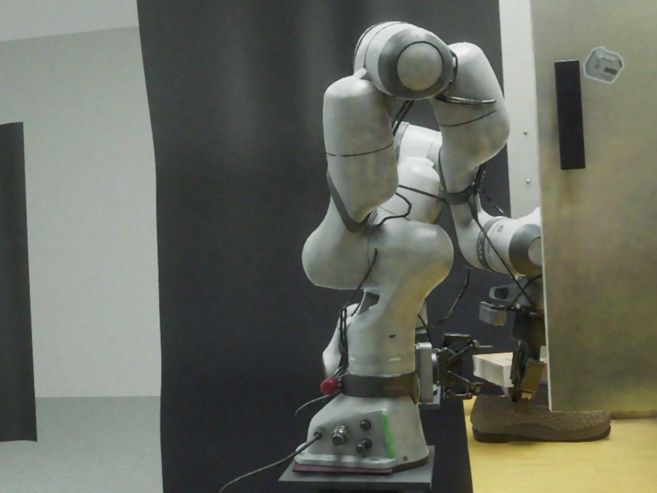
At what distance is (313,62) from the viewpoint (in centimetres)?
237.6

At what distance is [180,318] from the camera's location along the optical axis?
243.2 cm

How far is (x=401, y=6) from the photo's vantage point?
2.368m

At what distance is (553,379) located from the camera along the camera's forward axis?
3.548ft

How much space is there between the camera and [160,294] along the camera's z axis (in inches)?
96.33

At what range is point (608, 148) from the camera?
107.5 centimetres

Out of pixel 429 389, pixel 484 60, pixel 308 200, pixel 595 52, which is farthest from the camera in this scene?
pixel 308 200

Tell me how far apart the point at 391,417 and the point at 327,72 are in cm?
135.2

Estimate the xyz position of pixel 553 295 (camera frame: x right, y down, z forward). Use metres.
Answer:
(0.299, 0.066, 1.081)

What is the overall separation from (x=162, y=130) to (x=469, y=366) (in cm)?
116.4

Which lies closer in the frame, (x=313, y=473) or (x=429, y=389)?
(x=313, y=473)

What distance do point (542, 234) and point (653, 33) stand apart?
0.298 metres

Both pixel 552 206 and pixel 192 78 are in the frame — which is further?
pixel 192 78

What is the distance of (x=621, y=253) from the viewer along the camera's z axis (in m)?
1.073

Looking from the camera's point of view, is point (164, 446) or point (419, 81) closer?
point (419, 81)

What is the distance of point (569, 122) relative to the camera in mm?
1044

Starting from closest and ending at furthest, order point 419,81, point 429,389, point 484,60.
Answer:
1. point 419,81
2. point 484,60
3. point 429,389

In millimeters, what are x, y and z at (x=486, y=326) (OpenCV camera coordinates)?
(455, 230, 2325)

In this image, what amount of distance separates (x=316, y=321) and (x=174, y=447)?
2.000ft

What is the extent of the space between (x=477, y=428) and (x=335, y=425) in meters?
0.305

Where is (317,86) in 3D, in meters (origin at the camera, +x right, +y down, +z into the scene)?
(-0.033, -0.474, 2.364)

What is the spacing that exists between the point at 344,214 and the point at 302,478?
1.392 feet

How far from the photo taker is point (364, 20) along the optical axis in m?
2.370
